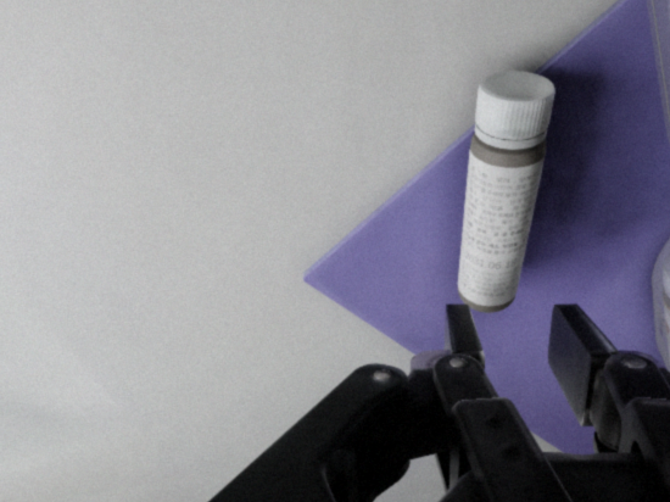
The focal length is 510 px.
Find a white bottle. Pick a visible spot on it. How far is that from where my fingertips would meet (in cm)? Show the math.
Where the fingertips would meet: at (509, 331), depth ≈ 16.9 cm
White bottle: at (489, 208), depth ≈ 15.4 cm
Forward = object depth - fingertip depth = 15.4 - 16.9 = -1.5 cm
Right of the fingertips ≈ -1.0 cm
Down from the fingertips ≈ -3.8 cm
Distance = √(forward² + right² + down²) = √((-1.5)² + (-1.0)² + (-3.8)²) = 4.2 cm
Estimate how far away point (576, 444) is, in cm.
32.4
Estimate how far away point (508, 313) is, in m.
0.222
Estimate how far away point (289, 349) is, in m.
0.218
